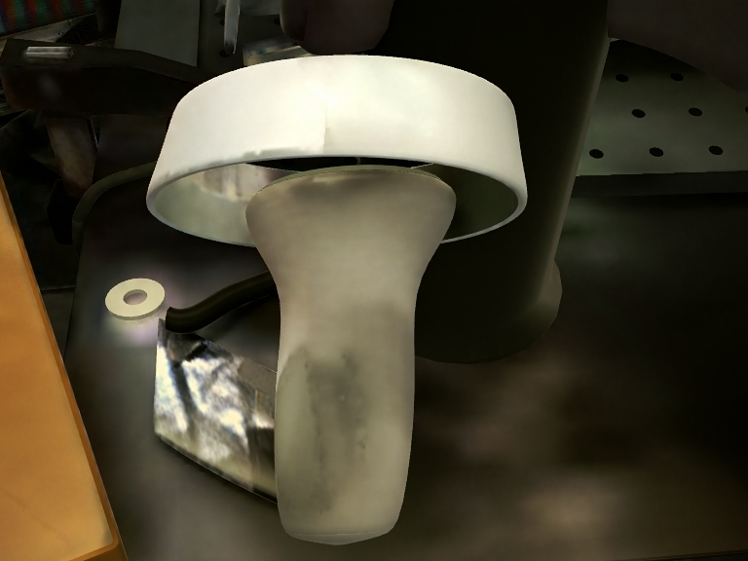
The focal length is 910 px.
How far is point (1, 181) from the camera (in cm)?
29.5
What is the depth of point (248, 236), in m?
0.250
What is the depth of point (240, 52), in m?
0.415
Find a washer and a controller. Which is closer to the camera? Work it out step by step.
Washer: pixel (122, 308), depth ≈ 32.8 cm
Controller: pixel (345, 218), depth ≈ 21.1 cm
Comparison: 21.1 < 32.8
Closer to the camera: controller
